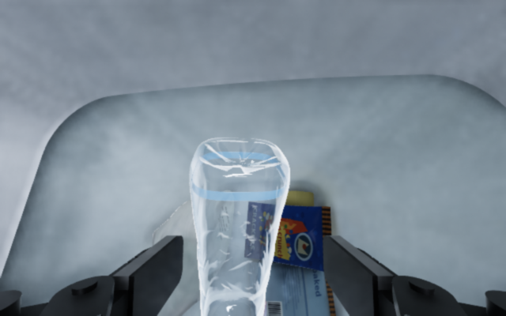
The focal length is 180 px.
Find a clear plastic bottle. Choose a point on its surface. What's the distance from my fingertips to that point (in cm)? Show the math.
Where the fingertips would meet: pixel (253, 254), depth ≈ 9.1 cm
Clear plastic bottle: pixel (233, 188), depth ≈ 8.3 cm
Forward = object depth − fingertip depth = 8.3 − 9.1 = -0.8 cm
Right of the fingertips ≈ -0.9 cm
Down from the fingertips ≈ -3.5 cm
Total distance = √(forward² + right² + down²) = √((-0.8)² + (-0.9)² + (-3.5)²) = 3.7 cm
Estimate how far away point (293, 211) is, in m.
0.23
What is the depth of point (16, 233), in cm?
6.1
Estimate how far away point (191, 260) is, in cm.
17.1
